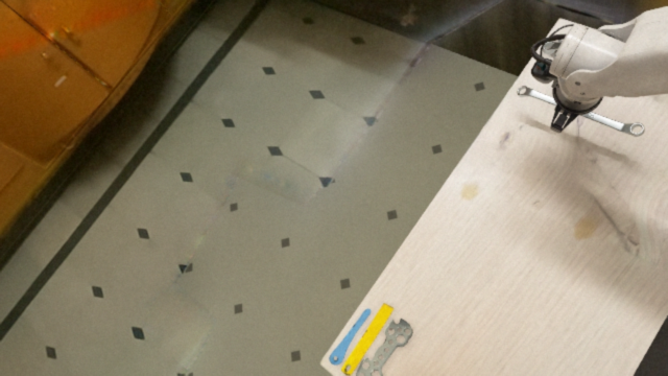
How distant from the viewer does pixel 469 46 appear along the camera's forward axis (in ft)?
6.61

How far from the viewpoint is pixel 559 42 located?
3.764 ft

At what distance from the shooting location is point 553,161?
1054 millimetres

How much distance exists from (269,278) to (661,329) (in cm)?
123.5

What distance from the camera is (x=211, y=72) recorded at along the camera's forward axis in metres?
2.53

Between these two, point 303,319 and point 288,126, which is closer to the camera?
point 303,319

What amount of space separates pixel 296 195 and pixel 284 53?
713 mm

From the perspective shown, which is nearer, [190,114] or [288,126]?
[288,126]

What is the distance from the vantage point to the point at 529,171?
1.06m

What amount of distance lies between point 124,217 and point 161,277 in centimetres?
36.8

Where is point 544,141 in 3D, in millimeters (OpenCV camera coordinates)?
(417, -92, 1076)

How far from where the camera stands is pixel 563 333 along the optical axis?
0.93 meters

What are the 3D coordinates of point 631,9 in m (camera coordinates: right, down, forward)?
(0.768, -0.458, 1.399)

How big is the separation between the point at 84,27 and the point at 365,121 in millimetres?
1227

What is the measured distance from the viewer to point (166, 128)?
8.130ft

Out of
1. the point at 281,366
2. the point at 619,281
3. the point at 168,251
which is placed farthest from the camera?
the point at 168,251

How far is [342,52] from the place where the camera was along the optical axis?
2310 mm
